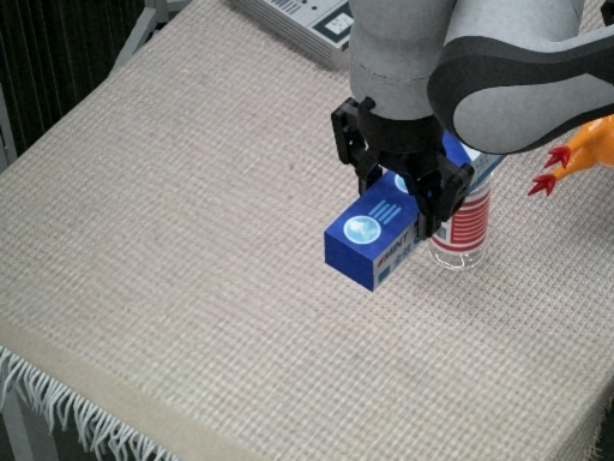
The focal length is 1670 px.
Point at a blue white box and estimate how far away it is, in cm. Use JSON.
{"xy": [374, 246], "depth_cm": 143.8}
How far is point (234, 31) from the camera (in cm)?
206.4
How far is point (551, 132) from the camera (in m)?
1.201
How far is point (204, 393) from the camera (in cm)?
171.8
